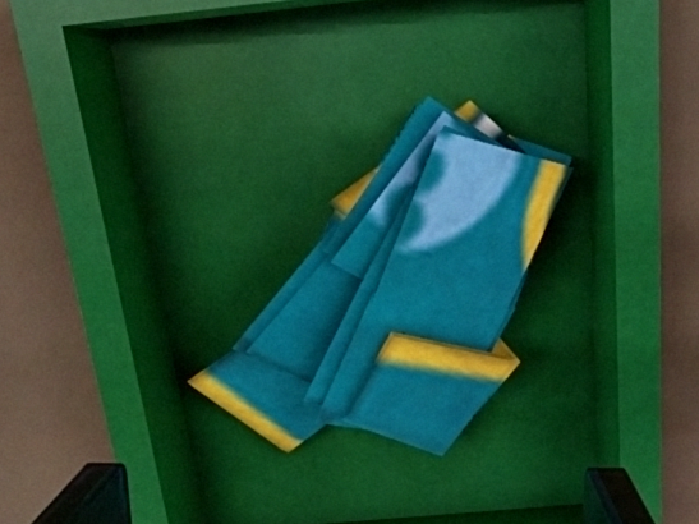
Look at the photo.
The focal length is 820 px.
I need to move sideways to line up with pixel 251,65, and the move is 82 mm left.
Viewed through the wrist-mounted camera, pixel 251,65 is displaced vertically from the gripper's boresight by 84 mm up.
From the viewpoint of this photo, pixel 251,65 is 442 mm away.
